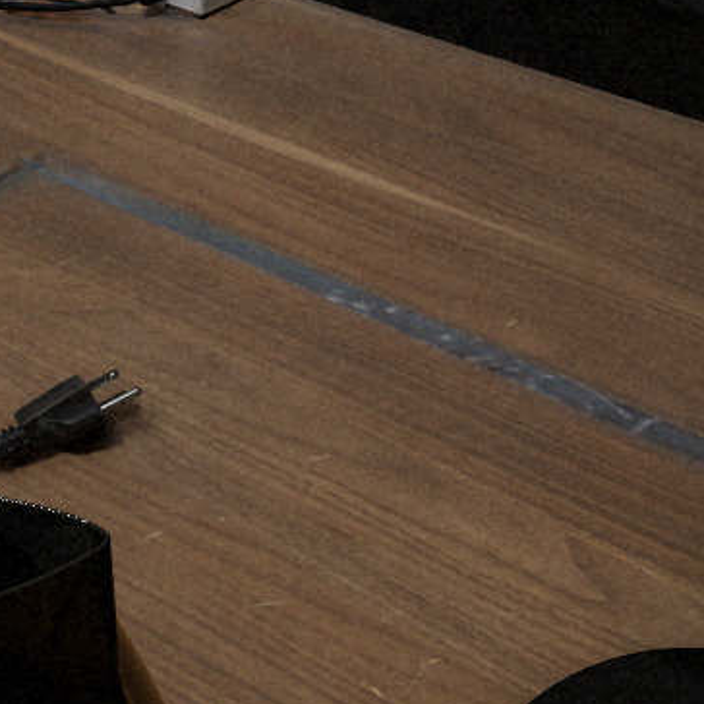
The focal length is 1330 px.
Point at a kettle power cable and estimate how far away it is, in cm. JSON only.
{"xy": [47, 424], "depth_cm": 60.6}
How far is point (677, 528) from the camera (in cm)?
57.1
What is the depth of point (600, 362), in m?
0.657
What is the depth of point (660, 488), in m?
0.590
